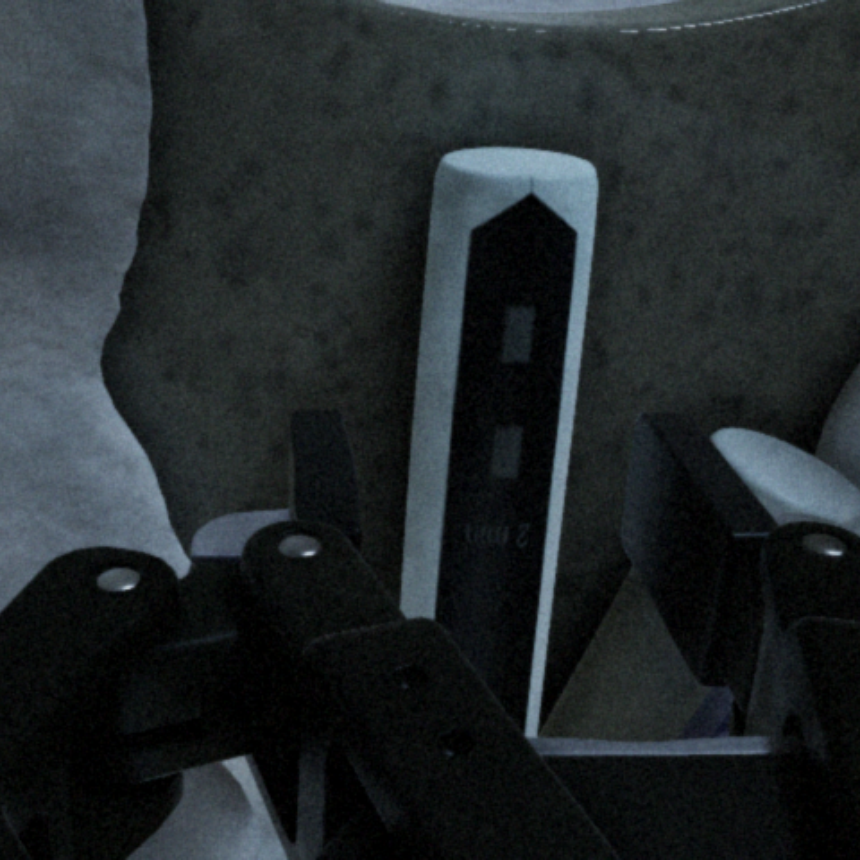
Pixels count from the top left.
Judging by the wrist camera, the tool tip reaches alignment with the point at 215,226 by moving up.
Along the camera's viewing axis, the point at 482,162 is 173 millimetres out.
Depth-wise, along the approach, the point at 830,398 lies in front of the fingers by 45 millimetres.
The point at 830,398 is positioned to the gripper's right.
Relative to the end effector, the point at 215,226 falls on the left.
